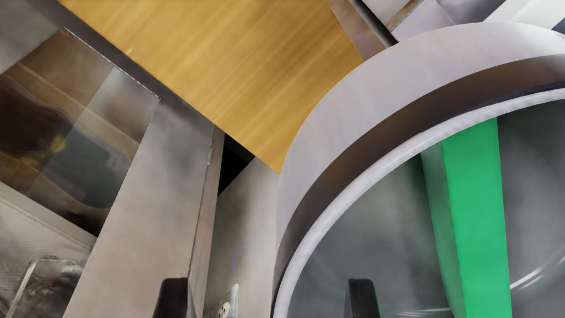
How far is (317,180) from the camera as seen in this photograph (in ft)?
0.37

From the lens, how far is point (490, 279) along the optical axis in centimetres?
15.2

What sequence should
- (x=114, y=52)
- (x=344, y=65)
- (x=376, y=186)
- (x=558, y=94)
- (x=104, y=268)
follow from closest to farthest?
(x=558, y=94) → (x=376, y=186) → (x=104, y=268) → (x=344, y=65) → (x=114, y=52)

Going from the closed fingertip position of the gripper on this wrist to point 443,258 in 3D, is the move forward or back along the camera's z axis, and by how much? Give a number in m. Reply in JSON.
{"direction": "forward", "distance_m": 0.040}

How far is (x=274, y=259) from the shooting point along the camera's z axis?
776 millimetres

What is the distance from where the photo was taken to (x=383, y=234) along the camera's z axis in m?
0.18

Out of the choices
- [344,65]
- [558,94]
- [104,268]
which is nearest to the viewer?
[558,94]

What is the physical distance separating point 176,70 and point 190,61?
2.4 centimetres

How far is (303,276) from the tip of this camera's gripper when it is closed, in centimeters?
4.4

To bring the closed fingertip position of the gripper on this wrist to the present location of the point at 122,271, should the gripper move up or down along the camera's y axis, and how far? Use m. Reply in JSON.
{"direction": "down", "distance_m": 0.081}

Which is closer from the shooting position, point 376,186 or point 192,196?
point 376,186

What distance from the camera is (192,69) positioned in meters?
0.69

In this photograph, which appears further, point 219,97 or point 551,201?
point 219,97

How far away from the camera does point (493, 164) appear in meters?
0.13

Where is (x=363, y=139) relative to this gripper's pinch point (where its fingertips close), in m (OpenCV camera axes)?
(0.021, -0.041, -0.025)

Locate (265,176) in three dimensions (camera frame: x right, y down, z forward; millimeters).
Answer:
(-34, 35, 1010)

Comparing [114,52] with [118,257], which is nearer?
[118,257]

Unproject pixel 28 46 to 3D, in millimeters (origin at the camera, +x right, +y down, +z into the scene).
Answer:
(-353, -156, 697)

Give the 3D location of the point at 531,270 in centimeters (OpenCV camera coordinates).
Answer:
(9.4, 4.2, 18.9)

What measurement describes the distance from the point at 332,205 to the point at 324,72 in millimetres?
623

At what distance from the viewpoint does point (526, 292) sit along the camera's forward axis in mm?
189

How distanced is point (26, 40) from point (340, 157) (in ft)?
2.37

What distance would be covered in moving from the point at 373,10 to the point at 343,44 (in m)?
0.41

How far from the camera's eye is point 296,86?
71.4 cm

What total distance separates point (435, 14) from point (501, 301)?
125mm

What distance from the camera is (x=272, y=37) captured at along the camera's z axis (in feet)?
2.22
